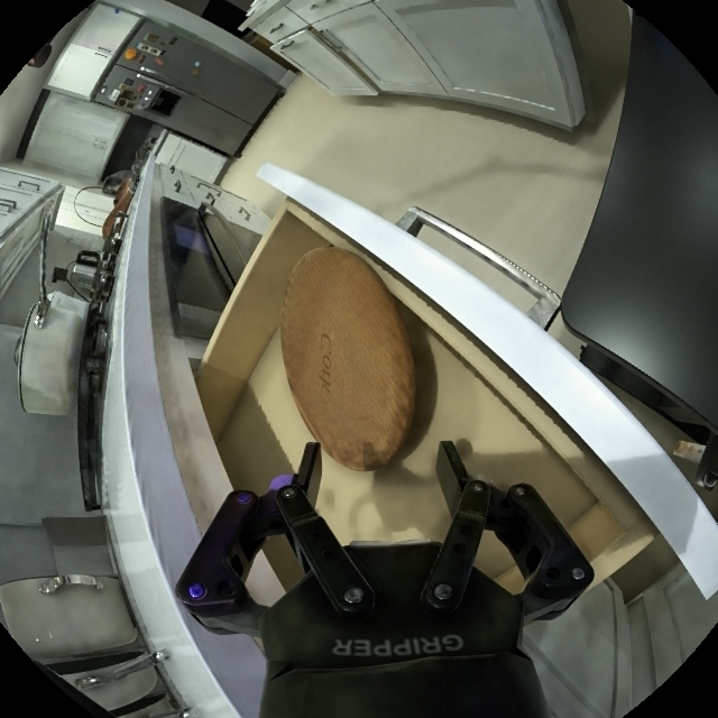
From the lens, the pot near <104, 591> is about 0.264 m away.
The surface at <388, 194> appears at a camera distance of 1.275 m.
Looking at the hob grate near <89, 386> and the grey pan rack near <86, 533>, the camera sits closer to the hob grate.
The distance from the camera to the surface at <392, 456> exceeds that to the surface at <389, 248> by 0.055 m.
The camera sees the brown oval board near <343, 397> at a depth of 0.236 m.
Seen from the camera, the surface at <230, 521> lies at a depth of 0.099 m.
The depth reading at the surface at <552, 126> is 0.792 m.
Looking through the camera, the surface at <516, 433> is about 0.189 m away.
